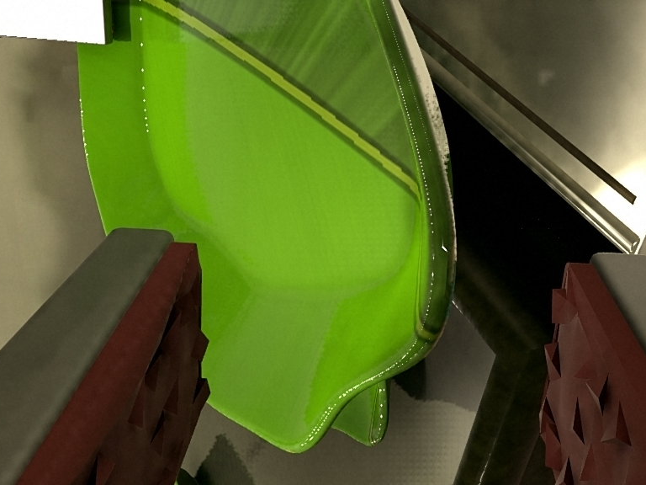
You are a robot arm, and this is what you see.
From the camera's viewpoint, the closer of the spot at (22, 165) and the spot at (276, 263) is the spot at (276, 263).
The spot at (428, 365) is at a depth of 28.0 cm.
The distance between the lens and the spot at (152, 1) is 27.0 cm.
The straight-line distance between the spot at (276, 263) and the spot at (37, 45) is 56.9 cm.
